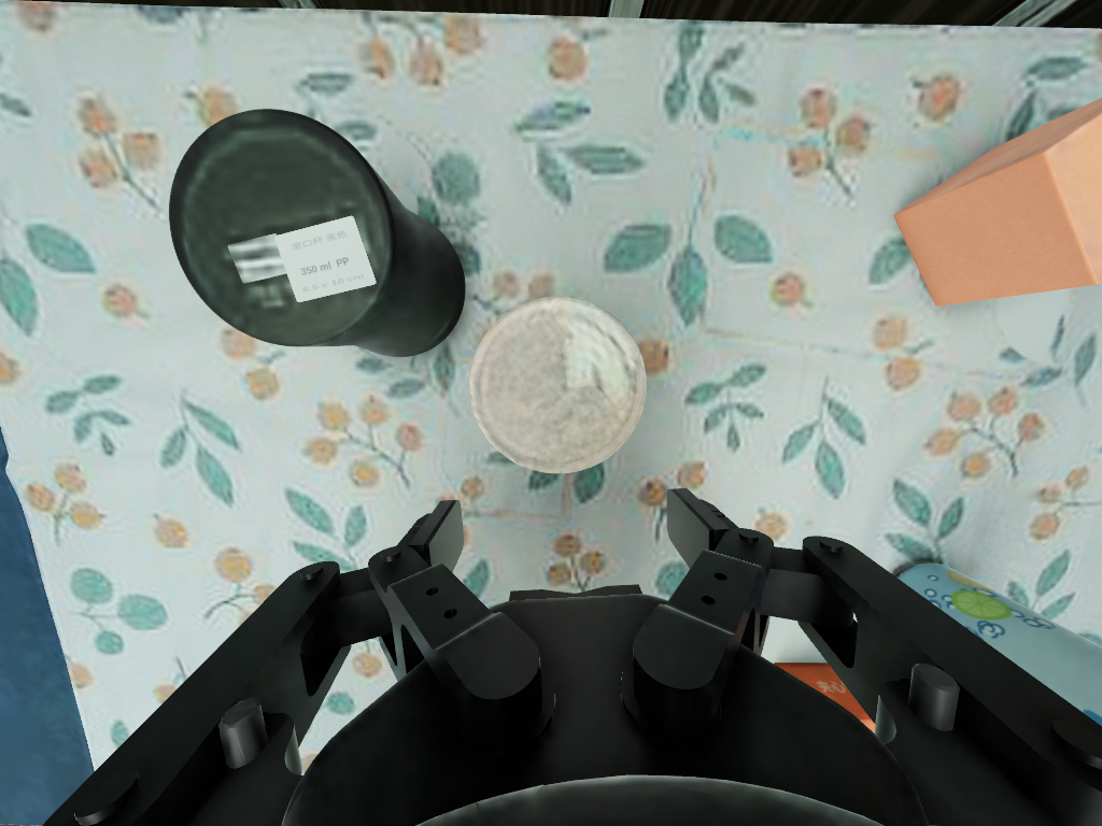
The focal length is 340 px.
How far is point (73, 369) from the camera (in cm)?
22.7
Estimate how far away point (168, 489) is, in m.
0.24
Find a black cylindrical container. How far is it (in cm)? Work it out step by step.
Pixel: (304, 193)
Endpoints: (233, 328), (380, 177)
Size in pixels = sqrt((380 - 233)**2 + (328 - 177)**2) = 211 px
Real size ~ 8.0 cm
Depth = focal length * real size / size in pixels = 340 * 8.0 / 211 = 12.9 cm
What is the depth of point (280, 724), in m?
0.06
